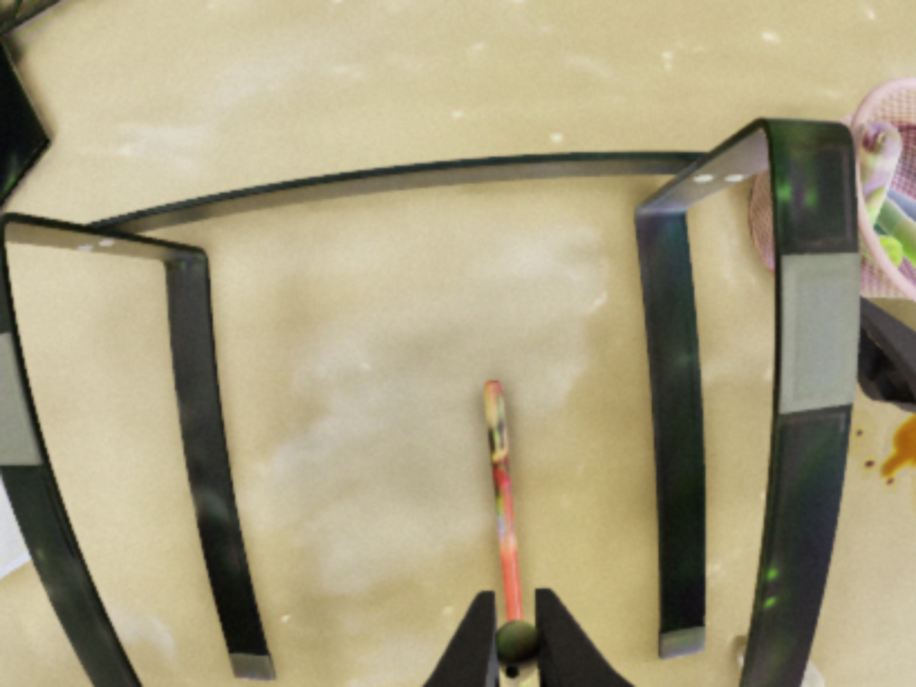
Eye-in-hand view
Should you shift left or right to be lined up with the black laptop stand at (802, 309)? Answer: right
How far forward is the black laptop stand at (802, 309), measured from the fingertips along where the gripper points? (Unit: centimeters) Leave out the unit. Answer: 4.6
